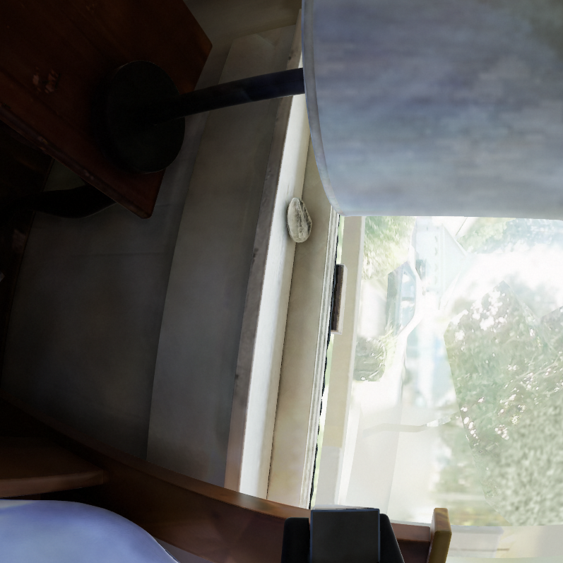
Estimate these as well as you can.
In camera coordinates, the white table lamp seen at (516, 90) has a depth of 16.7 cm.
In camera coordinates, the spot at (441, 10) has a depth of 16.2 cm.
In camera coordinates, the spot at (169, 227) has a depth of 55.1 cm.
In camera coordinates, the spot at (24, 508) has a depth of 22.7 cm.
